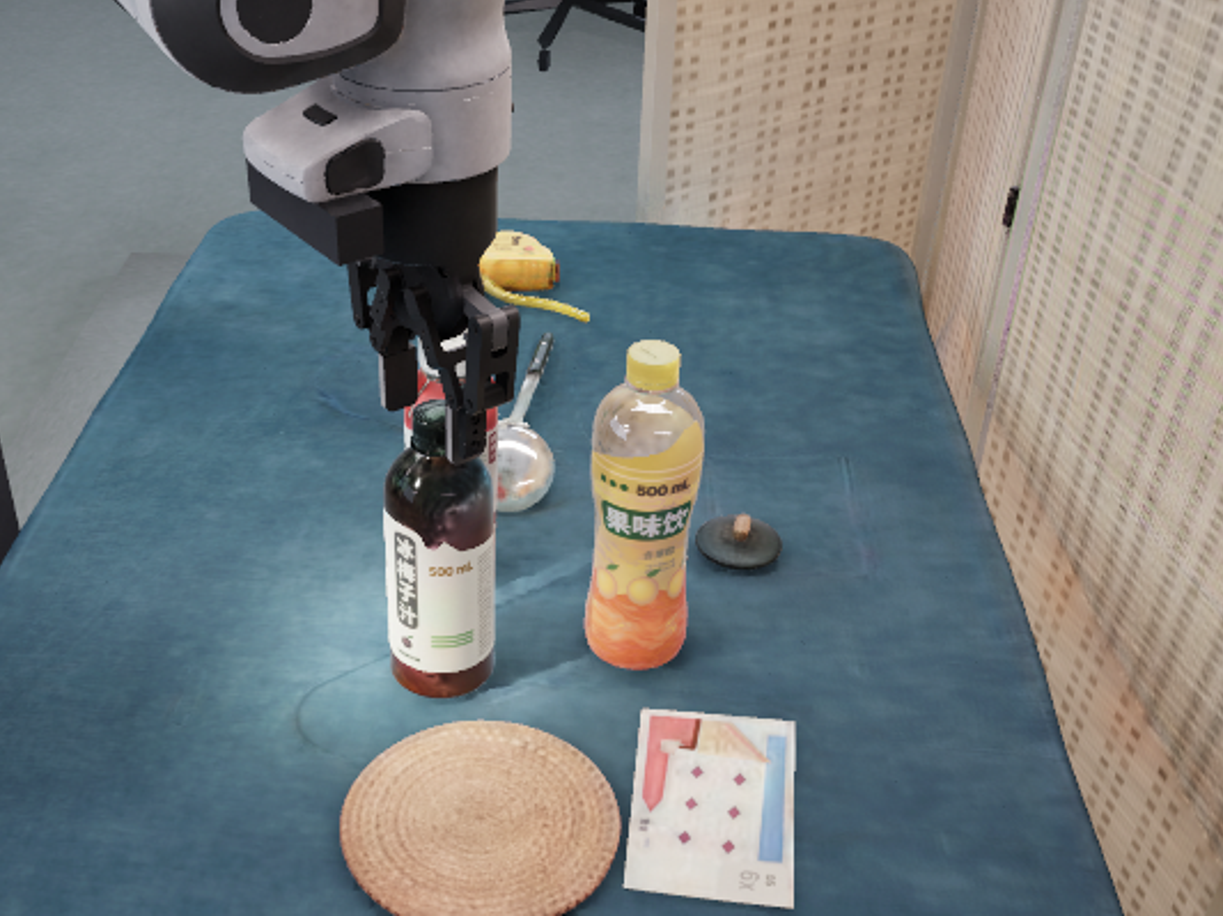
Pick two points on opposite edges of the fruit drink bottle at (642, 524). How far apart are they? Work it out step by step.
Actual span ≈ 5.8 cm
Edge pixels: (594, 521), (690, 527)
Span in pixels = √((690 − 594)² + (527 − 521)²) = 96 px
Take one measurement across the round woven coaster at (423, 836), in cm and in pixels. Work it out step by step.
Actual span ≈ 15.7 cm
Edge pixels: (340, 818), (619, 818)
Span in pixels = 619 − 340 = 279 px
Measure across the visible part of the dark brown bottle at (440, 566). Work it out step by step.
Actual span ≈ 6.4 cm
Edge pixels: (385, 567), (493, 566)
Span in pixels = √((493 − 385)² + (567 − 566)²) = 108 px
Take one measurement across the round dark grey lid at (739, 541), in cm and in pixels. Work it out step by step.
Actual span ≈ 6.1 cm
Edge pixels: (695, 541), (781, 541)
Span in pixels = 781 − 695 = 86 px
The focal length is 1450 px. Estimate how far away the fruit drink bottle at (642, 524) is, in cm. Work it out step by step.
Depth = focal length × actual span ÷ span in pixels = 1450 × 5.8 ÷ 96 = 87.6 cm
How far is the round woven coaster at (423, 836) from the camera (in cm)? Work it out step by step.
Depth = focal length × actual span ÷ span in pixels = 1450 × 15.7 ÷ 279 = 81.6 cm
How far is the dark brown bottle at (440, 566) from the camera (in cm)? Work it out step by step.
Depth = focal length × actual span ÷ span in pixels = 1450 × 6.4 ÷ 108 = 85.9 cm
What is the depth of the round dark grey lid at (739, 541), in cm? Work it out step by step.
Depth = focal length × actual span ÷ span in pixels = 1450 × 6.1 ÷ 86 = 102.8 cm
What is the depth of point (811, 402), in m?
1.206
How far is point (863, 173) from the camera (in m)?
1.724
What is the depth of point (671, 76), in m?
1.478
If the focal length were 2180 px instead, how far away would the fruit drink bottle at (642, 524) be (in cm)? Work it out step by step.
Depth = focal length × actual span ÷ span in pixels = 2180 × 5.8 ÷ 96 = 131.7 cm
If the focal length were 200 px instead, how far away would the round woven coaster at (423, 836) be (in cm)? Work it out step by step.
Depth = focal length × actual span ÷ span in pixels = 200 × 15.7 ÷ 279 = 11.3 cm
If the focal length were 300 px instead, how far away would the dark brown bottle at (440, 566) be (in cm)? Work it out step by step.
Depth = focal length × actual span ÷ span in pixels = 300 × 6.4 ÷ 108 = 17.8 cm
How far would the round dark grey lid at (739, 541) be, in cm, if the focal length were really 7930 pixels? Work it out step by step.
Depth = focal length × actual span ÷ span in pixels = 7930 × 6.1 ÷ 86 = 562.5 cm
